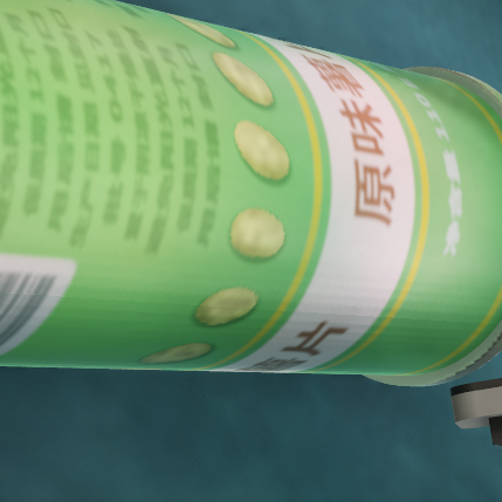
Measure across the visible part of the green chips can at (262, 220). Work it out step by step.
True span: about 6.5 cm
Edges: (259, 371), (267, 37)
Span in the image = sqrt((267 - 259)^2 + (371 - 37)^2) = 334 px
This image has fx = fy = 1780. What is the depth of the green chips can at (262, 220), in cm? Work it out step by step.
Distance = focal length * true span / span in the image = 1780 * 6.5 / 334 = 34.6 cm
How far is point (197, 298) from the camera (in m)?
0.316
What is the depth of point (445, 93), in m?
0.384
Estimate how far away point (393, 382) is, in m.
0.406
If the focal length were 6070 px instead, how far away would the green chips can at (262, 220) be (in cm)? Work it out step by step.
Distance = focal length * true span / span in the image = 6070 * 6.5 / 334 = 118.1 cm
